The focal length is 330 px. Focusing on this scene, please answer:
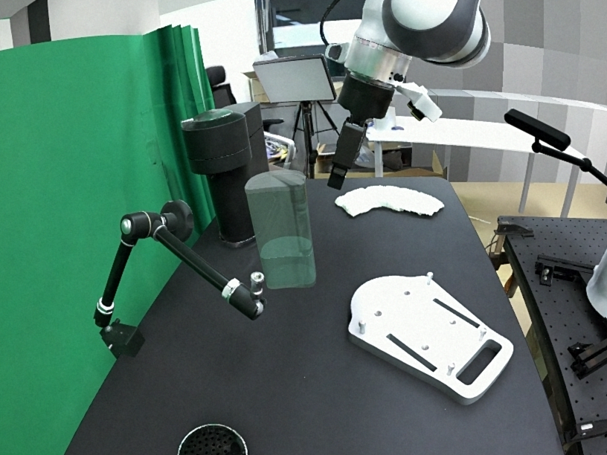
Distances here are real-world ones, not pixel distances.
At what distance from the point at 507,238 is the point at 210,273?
2.063 ft

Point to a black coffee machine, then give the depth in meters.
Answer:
(228, 141), 0.614 meters

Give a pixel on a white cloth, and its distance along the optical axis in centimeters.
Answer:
(420, 202), 81.5 centimeters

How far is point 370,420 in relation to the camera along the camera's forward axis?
0.37 m

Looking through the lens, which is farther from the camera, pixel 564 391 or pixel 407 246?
pixel 407 246

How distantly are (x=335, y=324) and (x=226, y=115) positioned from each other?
1.459 ft

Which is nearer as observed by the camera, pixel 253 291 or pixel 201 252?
pixel 253 291

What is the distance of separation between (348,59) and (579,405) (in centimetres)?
58.8

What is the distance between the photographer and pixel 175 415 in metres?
0.40

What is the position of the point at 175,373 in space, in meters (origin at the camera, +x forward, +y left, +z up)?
(0.467, 0.209, -0.234)

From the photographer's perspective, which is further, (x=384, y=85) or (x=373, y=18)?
(x=384, y=85)

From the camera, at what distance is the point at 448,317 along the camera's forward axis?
0.47 meters

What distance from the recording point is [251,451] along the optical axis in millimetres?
350

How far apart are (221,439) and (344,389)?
0.599 feet

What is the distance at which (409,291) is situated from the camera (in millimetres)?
541

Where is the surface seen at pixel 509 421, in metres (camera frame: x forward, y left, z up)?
(0.319, -0.262, -0.260)

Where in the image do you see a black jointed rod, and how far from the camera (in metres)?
[172, 236], 0.440 metres

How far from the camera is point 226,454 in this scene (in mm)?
318

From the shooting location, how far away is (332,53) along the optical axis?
0.44m

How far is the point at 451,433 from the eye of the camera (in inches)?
12.98
